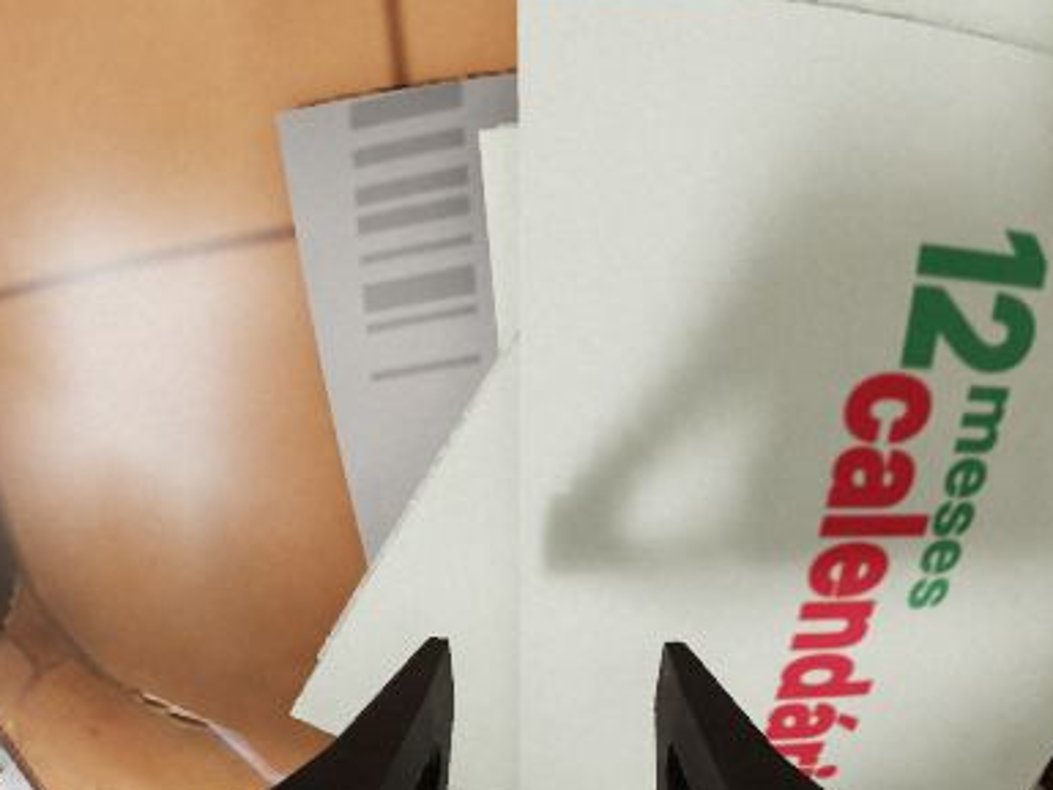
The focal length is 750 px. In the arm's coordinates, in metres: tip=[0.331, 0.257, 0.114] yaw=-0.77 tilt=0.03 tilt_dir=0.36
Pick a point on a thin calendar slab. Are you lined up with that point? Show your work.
Thin calendar slab: pixel (939, 373)
Going straight down, the gripper lands at: (555, 580)
Offset right in the picture ~ 0.061 m
Offset up in the picture ~ 0.040 m
Picture right, in the arm's axes = (cos(yaw), sin(yaw)) = (cos(-0.77), sin(-0.77)) = (0.718, -0.696)
Picture up, in the arm's axes = (-sin(yaw), cos(yaw)) = (0.696, 0.718)
Move = offset right * picture right + offset up * picture up = 0.061 * (0.718, -0.696) + 0.040 * (0.696, 0.718) = (0.072, -0.014) m
New position = tip + move = (0.331, 0.257) + (0.072, -0.014) = (0.403, 0.243) m
Distance to move = sqrt(0.072**2 + (-0.014)**2) = 0.073 m
Lined up (within 0.02 m)? 0.073 >= 0.02, so no
